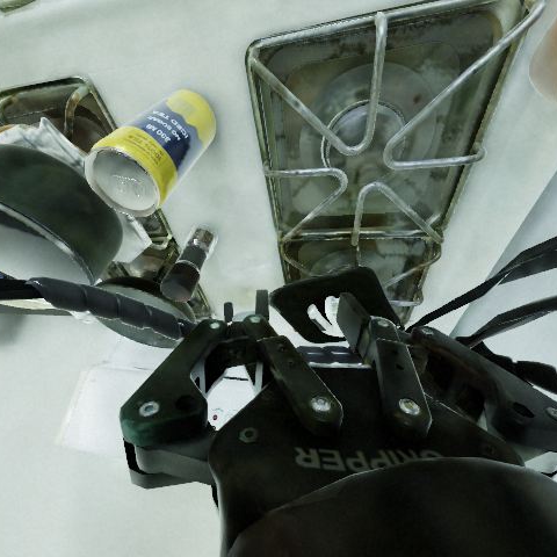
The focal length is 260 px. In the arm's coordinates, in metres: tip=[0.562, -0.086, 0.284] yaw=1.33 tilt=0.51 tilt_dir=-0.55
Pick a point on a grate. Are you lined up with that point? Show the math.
Grate: at (532, 9)
Spot straight below the gripper: (313, 161)
Gap right in the picture ≈ 0.120 m
Gap up in the picture ≈ 0.140 m
Picture right, in the arm's axes = (cos(yaw), sin(yaw)) = (cos(1.33), sin(1.33)) = (0.238, 0.971)
Picture up, in the arm's axes = (-sin(yaw), cos(yaw)) = (-0.971, 0.238)
Move = gap right * picture right + gap up * picture up = 0.120 * (0.238, 0.971) + 0.140 * (-0.971, 0.238) = (-0.107, 0.150) m
Goal = tip + move = (0.562, -0.086) + (-0.107, 0.150) = (0.455, 0.064) m
Length of the move = sqrt((-0.107)^2 + 0.150^2) = 0.184 m
Lined up (within 0.02 m)? 0.184 >= 0.02, so no
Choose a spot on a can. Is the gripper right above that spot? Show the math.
Can: at (165, 132)
Spot straight below the gripper: (313, 161)
Gap right in the picture ≈ -0.122 m
Gap up in the picture ≈ 0.059 m
Picture right, in the arm's axes = (cos(yaw), sin(yaw)) = (cos(1.33), sin(1.33)) = (0.238, 0.971)
Picture up, in the arm's axes = (-sin(yaw), cos(yaw)) = (-0.971, 0.238)
Move = gap right * picture right + gap up * picture up = -0.122 * (0.238, 0.971) + 0.059 * (-0.971, 0.238) = (-0.086, -0.104) m
Goal = tip + move = (0.562, -0.086) + (-0.086, -0.104) = (0.476, -0.190) m
Length of the move = sqrt((-0.086)^2 + (-0.104)^2) = 0.135 m
Lined up (within 0.02 m)? 0.135 >= 0.02, so no
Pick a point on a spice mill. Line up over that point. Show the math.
Spice mill: at (176, 276)
Spot straight below the gripper: (313, 161)
Gap right in the picture ≈ -0.141 m
Gap up in the picture ≈ -0.104 m
Picture right, in the arm's axes = (cos(yaw), sin(yaw)) = (cos(1.33), sin(1.33)) = (0.238, 0.971)
Picture up, in the arm's axes = (-sin(yaw), cos(yaw)) = (-0.971, 0.238)
Move = gap right * picture right + gap up * picture up = -0.141 * (0.238, 0.971) + (-0.104) * (-0.971, 0.238) = (0.067, -0.162) m
Goal = tip + move = (0.562, -0.086) + (0.067, -0.162) = (0.629, -0.248) m
Length of the move = sqrt(0.067^2 + (-0.162)^2) = 0.175 m
Lined up before the move (within 0.02 m)? 0.175 >= 0.02, so no
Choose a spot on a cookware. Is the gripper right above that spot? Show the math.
Cookware: at (21, 248)
Spot straight below the gripper: (313, 161)
Gap right in the picture ≈ -0.274 m
Gap up in the picture ≈ -0.049 m
Picture right, in the arm's axes = (cos(yaw), sin(yaw)) = (cos(1.33), sin(1.33)) = (0.238, 0.971)
Picture up, in the arm's axes = (-sin(yaw), cos(yaw)) = (-0.971, 0.238)
Move = gap right * picture right + gap up * picture up = -0.274 * (0.238, 0.971) + (-0.049) * (-0.971, 0.238) = (-0.018, -0.278) m
Goal = tip + move = (0.562, -0.086) + (-0.018, -0.278) = (0.544, -0.364) m
Length of the move = sqrt((-0.018)^2 + (-0.278)^2) = 0.279 m
Lined up (within 0.02 m)? 0.279 >= 0.02, so no
